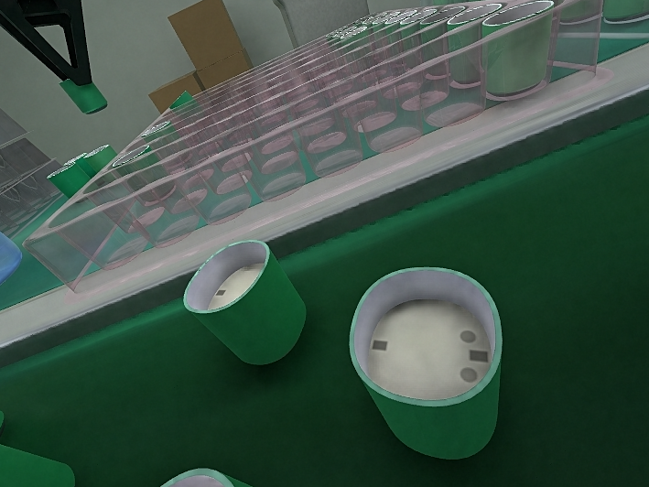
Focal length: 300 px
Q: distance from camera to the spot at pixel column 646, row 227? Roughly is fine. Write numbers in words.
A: Ten centimetres.
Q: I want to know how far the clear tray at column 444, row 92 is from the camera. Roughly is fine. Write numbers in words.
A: Fourteen centimetres.
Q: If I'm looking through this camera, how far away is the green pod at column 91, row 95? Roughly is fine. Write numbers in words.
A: Thirty-three centimetres.
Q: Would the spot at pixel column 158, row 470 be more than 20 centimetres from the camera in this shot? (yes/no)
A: No.
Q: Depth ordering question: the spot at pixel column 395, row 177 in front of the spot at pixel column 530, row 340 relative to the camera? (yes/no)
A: No.
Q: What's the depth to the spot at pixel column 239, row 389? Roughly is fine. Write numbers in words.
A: Ten centimetres.
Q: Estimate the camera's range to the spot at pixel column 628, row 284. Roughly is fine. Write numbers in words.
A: Eight centimetres.
